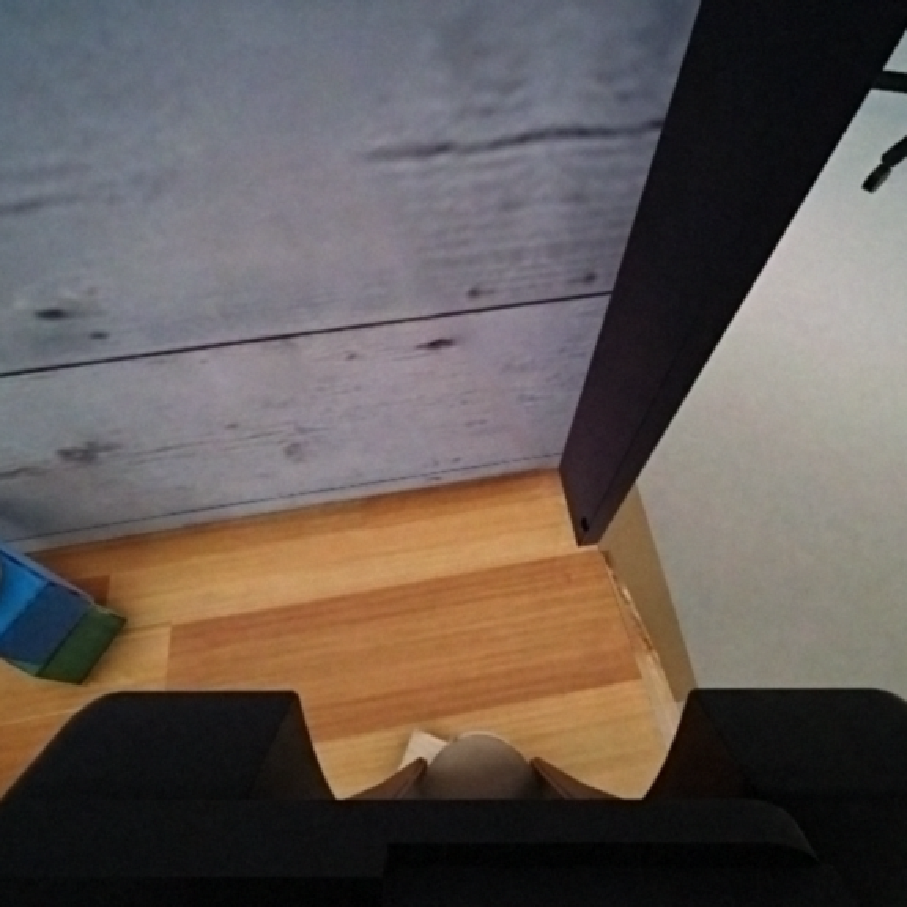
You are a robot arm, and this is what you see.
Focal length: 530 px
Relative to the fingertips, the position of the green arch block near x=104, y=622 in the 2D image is higher.
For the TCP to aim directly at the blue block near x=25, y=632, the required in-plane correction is 16.3 cm left and 0.3 cm up.
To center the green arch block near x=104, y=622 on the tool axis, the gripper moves 15.9 cm left and 1.7 cm down.
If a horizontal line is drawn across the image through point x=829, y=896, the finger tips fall above it.
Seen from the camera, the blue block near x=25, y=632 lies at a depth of 19.4 cm.
